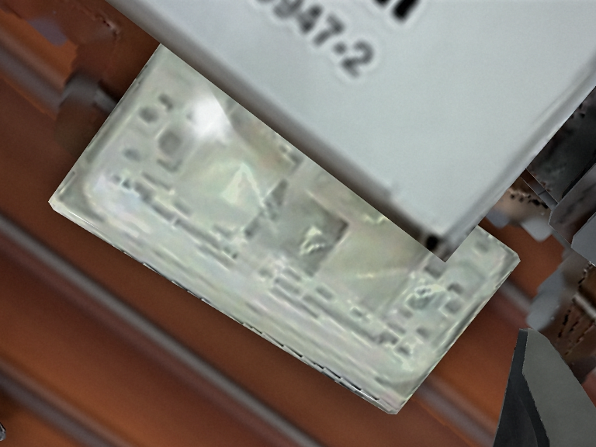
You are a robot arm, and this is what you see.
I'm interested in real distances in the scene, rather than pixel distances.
[request] Distance between pixel (460, 115) and pixel (217, 282) please
[reply] Roughly 11.2 centimetres in a straight line.
[request] i need the depth for pixel (531, 154)
[reply] 12.6 centimetres.
[request] What's the camera depth reading for pixel (217, 282)?
[reply] Its depth is about 21.4 centimetres.
[request] camera to pixel (587, 419) distance pls
[reply] Looks like 10.1 centimetres.
[request] does pixel (234, 5) sit further than 5 centimetres away from the lens
(yes/no)
[reply] yes
[request] What depth does the camera see pixel (190, 12) at?
[reply] Roughly 11.5 centimetres.
